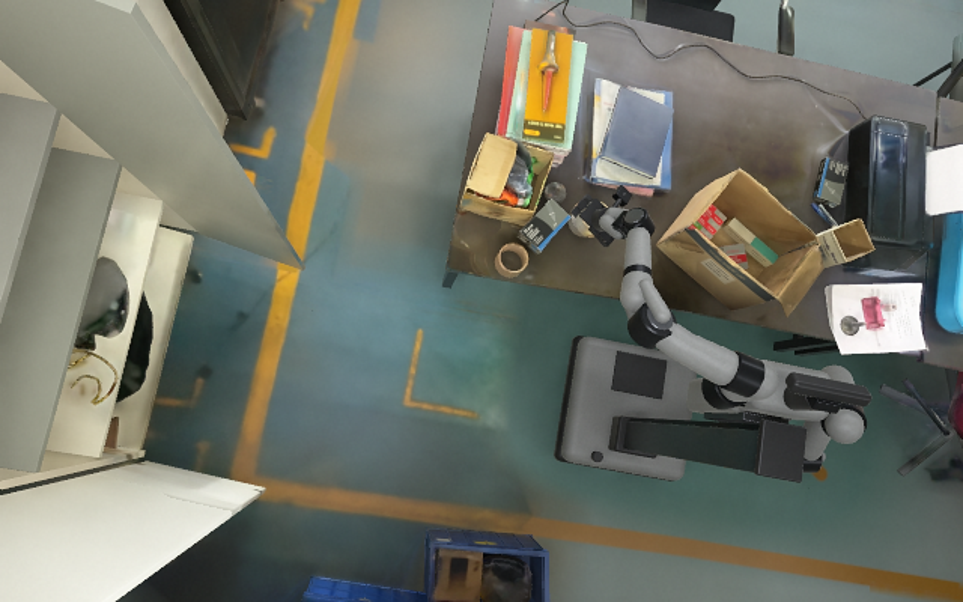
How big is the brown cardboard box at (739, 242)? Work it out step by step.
Real span ≈ 41.6 cm
Edges: (690, 200), (803, 296)
Span in pixels = √((803 - 690)² + (296 - 200)²) = 148 px
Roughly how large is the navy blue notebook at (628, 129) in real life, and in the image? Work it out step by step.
Real span ≈ 18.4 cm
Edges: (607, 123), (664, 141)
Span in pixels = √((664 - 607)² + (141 - 123)²) = 60 px
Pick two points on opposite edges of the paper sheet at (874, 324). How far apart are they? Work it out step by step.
Real span ≈ 21.4 cm
Edges: (874, 284), (875, 353)
Span in pixels = √((875 - 874)² + (353 - 284)²) = 69 px
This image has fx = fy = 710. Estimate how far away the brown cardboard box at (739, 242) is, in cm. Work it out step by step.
Depth = focal length × real span / span in pixels = 710 × 41.6 / 148 = 199.6 cm
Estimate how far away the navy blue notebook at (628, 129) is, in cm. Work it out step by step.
Depth = focal length × real span / span in pixels = 710 × 18.4 / 60 = 217.7 cm
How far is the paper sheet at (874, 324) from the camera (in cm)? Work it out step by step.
Depth = focal length × real span / span in pixels = 710 × 21.4 / 69 = 220.2 cm
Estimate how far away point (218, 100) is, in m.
2.59
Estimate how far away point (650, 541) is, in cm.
277.5
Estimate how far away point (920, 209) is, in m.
2.13
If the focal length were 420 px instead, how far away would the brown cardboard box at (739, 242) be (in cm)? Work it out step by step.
Depth = focal length × real span / span in pixels = 420 × 41.6 / 148 = 118.1 cm
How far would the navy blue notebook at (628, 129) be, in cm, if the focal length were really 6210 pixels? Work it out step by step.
Depth = focal length × real span / span in pixels = 6210 × 18.4 / 60 = 1904.4 cm
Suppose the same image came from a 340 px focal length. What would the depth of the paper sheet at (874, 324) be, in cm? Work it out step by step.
Depth = focal length × real span / span in pixels = 340 × 21.4 / 69 = 105.4 cm
